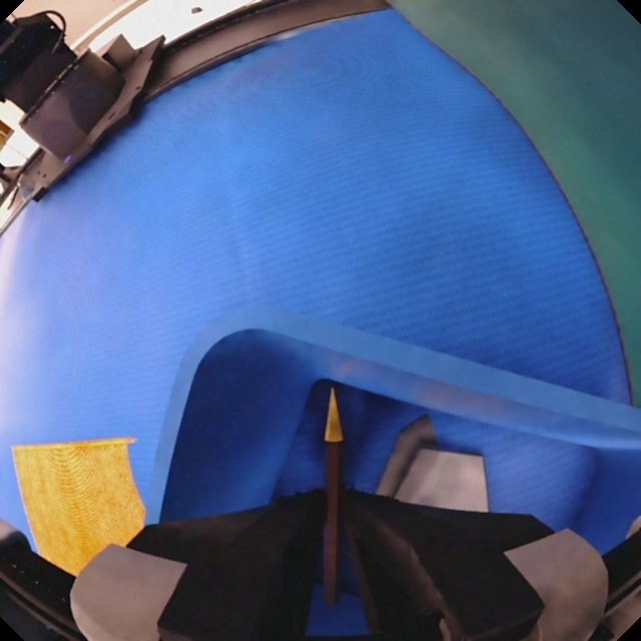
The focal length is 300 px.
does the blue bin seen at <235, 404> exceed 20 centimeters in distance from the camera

No.

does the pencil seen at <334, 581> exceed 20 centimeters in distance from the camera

No.

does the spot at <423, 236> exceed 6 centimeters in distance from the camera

Yes.

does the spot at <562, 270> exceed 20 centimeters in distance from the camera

No.

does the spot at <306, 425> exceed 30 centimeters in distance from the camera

No.

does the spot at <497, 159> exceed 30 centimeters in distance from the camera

No.

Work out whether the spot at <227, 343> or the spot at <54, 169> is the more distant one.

The spot at <54, 169>.

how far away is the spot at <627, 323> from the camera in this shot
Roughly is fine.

Approx. 9 centimeters.

